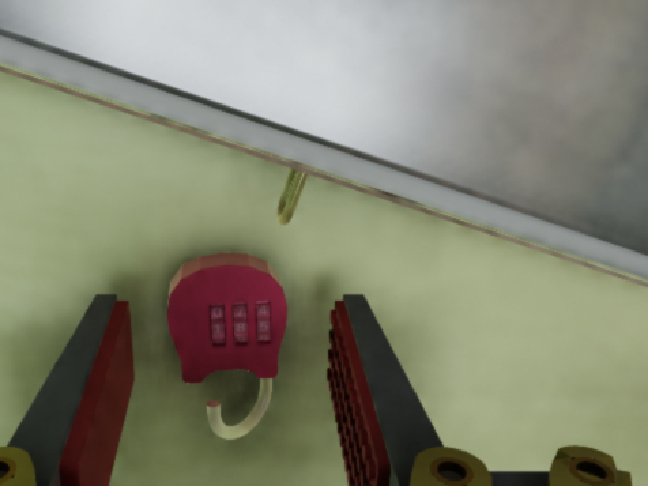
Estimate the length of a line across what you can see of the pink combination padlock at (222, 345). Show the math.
Real span ≈ 2.7 cm
Edge pixels: (174, 345), (280, 345)
Span in pixels = 280 − 174 = 106 px
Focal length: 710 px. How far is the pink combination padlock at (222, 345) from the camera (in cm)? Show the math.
Depth = focal length × real span / span in pixels = 710 × 2.7 / 106 = 18.1 cm
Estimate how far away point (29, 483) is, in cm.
9.9
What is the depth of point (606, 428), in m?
0.209
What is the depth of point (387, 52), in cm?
17.7
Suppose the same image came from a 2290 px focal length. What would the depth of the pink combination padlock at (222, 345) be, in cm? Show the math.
Depth = focal length × real span / span in pixels = 2290 × 2.7 / 106 = 58.3 cm
